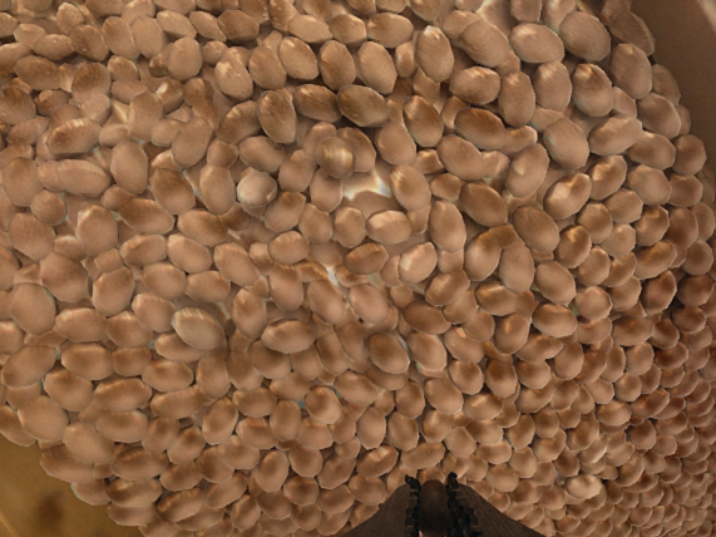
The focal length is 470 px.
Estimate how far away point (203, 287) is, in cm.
15.2
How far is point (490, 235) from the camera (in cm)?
14.6
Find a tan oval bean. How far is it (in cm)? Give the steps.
Position in the image: (188, 319)
Endpoints: (184, 307), (211, 348)
Size in pixels = √((211 − 184)² + (348 − 307)²) = 49 px
Real size ≈ 1.6 cm
Distance from the camera = focal length × real size / size in pixels = 470 × 1.6 / 49 = 15.3 cm
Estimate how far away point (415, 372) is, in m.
0.17
